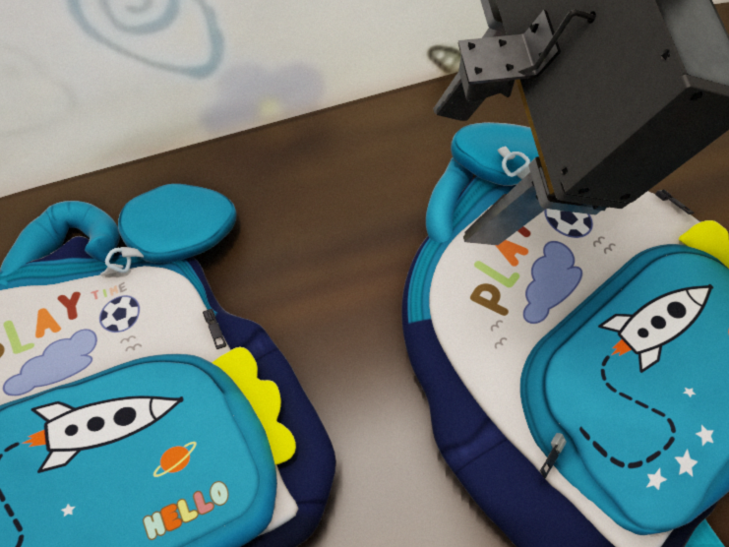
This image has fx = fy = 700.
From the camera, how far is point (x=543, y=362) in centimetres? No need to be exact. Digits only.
48
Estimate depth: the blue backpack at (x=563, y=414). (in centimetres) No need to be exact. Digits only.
46
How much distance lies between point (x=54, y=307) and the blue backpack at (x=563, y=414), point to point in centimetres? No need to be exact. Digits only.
39
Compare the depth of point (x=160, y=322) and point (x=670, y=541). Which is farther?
point (x=160, y=322)
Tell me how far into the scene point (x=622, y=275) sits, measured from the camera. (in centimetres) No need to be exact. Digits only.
50
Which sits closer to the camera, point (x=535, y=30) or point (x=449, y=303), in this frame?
point (x=535, y=30)
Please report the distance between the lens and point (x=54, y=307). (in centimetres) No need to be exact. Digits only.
55
